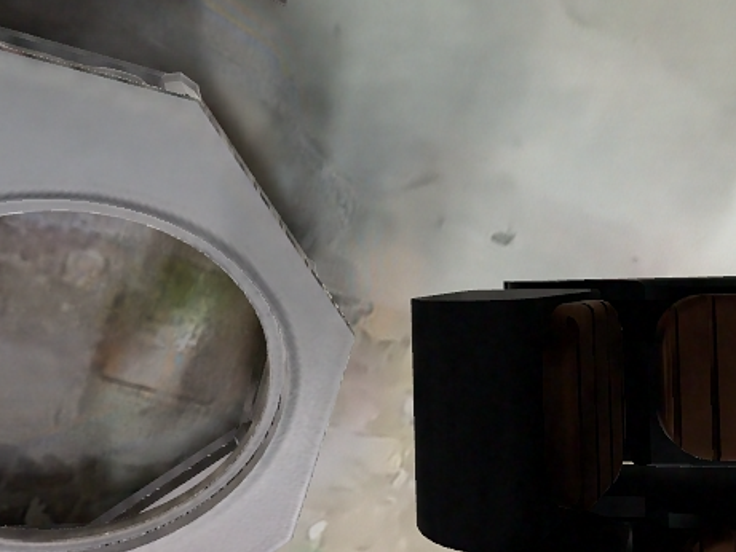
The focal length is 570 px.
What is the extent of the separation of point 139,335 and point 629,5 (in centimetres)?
13.9

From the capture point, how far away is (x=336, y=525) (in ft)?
0.57

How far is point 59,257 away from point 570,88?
0.400 ft

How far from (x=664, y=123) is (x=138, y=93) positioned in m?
0.14

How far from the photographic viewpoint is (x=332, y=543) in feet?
0.58

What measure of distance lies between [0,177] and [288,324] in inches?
1.82

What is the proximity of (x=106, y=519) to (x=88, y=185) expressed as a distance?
9.7cm

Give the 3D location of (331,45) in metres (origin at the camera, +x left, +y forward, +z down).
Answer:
(0.007, 0.117, -0.048)

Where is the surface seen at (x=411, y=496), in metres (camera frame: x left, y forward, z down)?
(-0.014, 0.178, 0.069)

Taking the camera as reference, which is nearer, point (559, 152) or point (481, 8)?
point (481, 8)

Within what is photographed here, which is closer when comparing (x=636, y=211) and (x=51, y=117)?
(x=51, y=117)

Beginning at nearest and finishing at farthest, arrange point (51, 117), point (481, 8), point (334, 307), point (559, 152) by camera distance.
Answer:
point (51, 117)
point (334, 307)
point (481, 8)
point (559, 152)

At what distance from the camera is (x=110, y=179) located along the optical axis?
0.08 metres

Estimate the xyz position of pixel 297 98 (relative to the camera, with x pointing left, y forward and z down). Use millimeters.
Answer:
(14, 119, -37)

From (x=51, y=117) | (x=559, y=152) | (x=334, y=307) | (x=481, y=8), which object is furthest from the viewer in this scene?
(x=559, y=152)

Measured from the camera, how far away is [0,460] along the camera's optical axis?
132 millimetres

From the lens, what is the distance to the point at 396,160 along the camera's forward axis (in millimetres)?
131

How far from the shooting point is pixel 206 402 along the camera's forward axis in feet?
0.47

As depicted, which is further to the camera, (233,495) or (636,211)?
(636,211)

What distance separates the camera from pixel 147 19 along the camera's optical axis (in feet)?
0.35

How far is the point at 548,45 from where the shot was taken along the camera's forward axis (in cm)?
13.1

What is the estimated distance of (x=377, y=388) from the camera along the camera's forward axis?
0.16m

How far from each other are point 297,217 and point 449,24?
5.4cm
